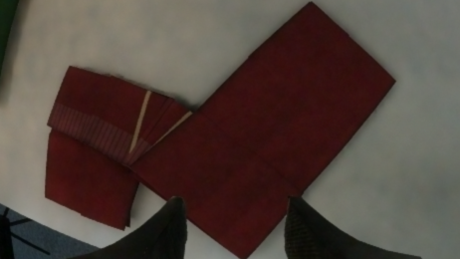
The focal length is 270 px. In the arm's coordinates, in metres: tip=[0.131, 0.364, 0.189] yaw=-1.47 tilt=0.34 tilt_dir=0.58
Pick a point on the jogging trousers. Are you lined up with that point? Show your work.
Jogging trousers: at (324, 74)
Going straight down, the gripper lands at: (258, 169)
Gap right in the picture: about 0.063 m
Gap up in the picture: about 0.091 m
Picture right, in the arm's axes = (cos(yaw), sin(yaw)) = (cos(-1.47), sin(-1.47)) = (0.101, -0.995)
Picture up, in the arm's axes = (-sin(yaw), cos(yaw)) = (0.995, 0.101)
Move = gap right * picture right + gap up * picture up = 0.063 * (0.101, -0.995) + 0.091 * (0.995, 0.101) = (0.097, -0.053) m
Goal = tip + move = (0.131, 0.364) + (0.097, -0.053) = (0.228, 0.311) m
Length of the move = sqrt(0.097^2 + (-0.053)^2) = 0.111 m
Lined up (within 0.02 m)? 0.111 >= 0.02, so no
